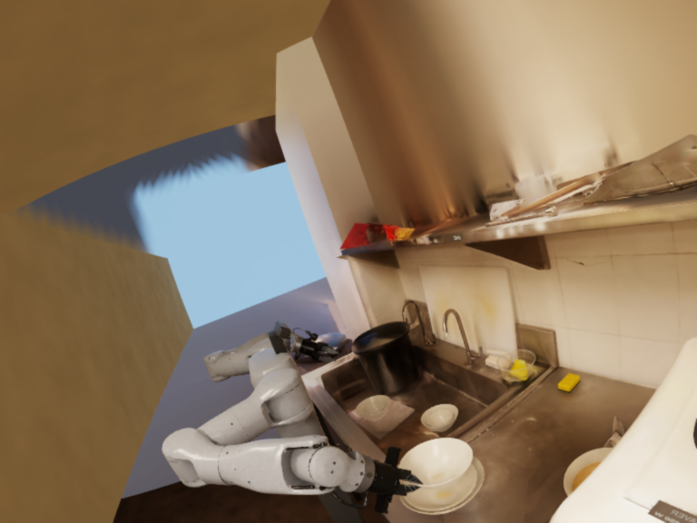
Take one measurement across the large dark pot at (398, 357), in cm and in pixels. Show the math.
Real span ≈ 26.0 cm
Edges: (363, 365), (414, 353)
Span in the image = √((414 − 363)² + (365 − 353)²) = 52 px
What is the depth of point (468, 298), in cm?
135.0
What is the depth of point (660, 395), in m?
0.224
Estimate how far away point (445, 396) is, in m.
1.401
